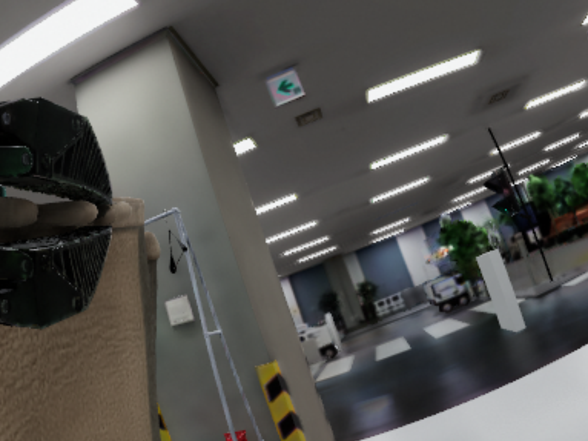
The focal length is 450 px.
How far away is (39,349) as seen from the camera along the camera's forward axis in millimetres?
181

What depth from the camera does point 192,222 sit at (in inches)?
83.51

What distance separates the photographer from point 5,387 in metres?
0.158

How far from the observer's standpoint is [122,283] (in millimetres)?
238

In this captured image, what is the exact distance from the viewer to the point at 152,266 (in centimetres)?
27.0

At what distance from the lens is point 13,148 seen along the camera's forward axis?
107 mm

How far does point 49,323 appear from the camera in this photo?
4.96 inches

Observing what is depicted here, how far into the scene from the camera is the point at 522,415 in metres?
0.305

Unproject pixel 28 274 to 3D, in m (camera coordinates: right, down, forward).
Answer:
(-0.077, 0.016, 0.114)

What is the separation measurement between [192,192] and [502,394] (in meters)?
1.924

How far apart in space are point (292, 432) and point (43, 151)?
199.1 cm

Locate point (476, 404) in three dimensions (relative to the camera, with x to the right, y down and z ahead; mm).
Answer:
(175, 176, 380)

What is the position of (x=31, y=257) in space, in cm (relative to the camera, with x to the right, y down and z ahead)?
(-7.9, 1.2, 11.9)

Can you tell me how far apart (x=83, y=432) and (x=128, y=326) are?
2.64 inches

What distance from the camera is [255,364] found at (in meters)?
1.955
